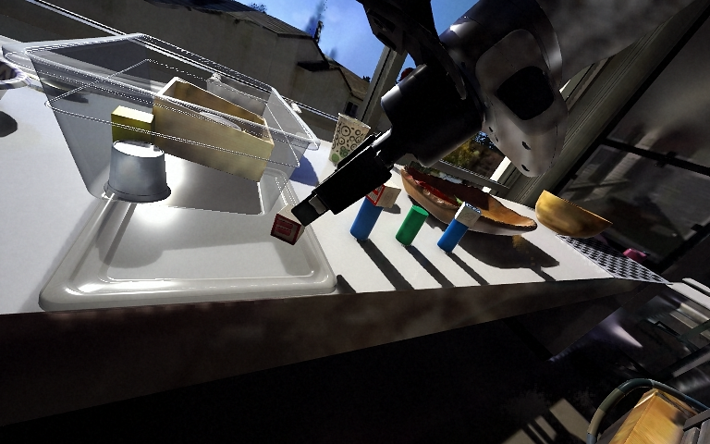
> So how far away from us is the black-and-white patterned mat at column 591, row 251 in this picture?
[A] 162.4 centimeters
[B] 99.5 centimeters
[B]
> So how far away from us is the green cylinder at column 410, row 230 in this picture?
[A] 38.0 centimeters
[B] 21.5 centimeters
[C] 67.4 centimeters
[A]
> So how far away from us is the clear plastic bin at column 153, row 167 in this picture?
[A] 20.8 centimeters
[B] 43.9 centimeters
[C] 9.9 centimeters
[A]
> So how far away from us is the golden-brown bowl at column 565, row 221 in this picture?
[A] 198.5 centimeters
[B] 110.3 centimeters
[B]
> So how far away from us is the blue cylinder at column 368, row 215 in this picture?
[A] 33.1 centimeters
[B] 70.1 centimeters
[C] 7.4 centimeters
[D] 15.6 centimeters
[A]
> So how far away from us is the surface at column 18, row 400 in this picture?
[A] 16.3 centimeters
[B] 27.6 centimeters
[A]
